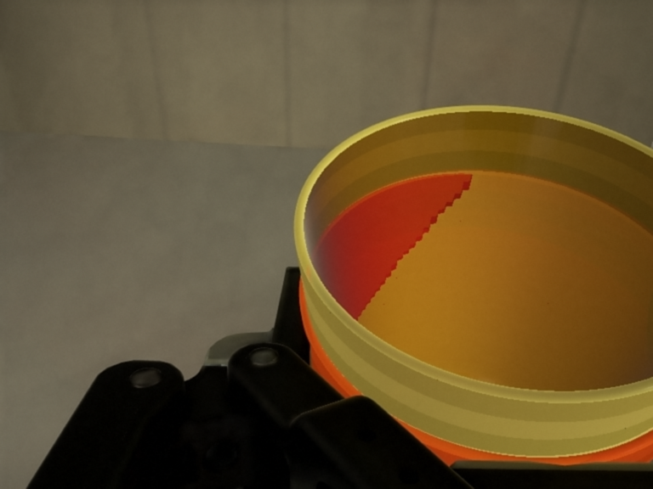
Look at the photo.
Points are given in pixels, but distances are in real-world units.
Distance from the point at 110,164 to the point at 176,143?
3.5 centimetres
What distance separates the point at 110,164 from the camera?
34.4 centimetres
What distance separates the point at 315,396 from the camera?
10.8 centimetres
If you measured straight from the point at 41,154 to the point at 353,468 with a ruler, what would you get?
30.8 centimetres
Can you tell how far the point at 176,143 is from the camera?
36.0 centimetres
